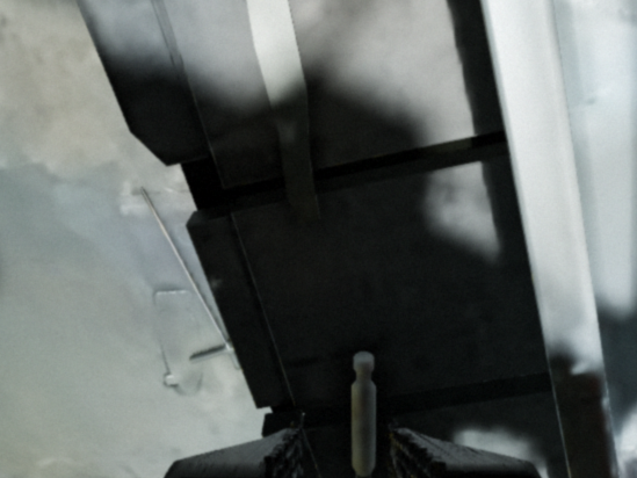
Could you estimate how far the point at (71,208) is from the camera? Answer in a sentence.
That's 20.4 inches.
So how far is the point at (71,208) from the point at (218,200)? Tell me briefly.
Approximately 15.0 inches.
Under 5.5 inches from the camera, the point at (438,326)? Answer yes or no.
no
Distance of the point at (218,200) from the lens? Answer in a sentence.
I'd estimate 7.2 inches.
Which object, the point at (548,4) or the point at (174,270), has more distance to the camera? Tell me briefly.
the point at (174,270)
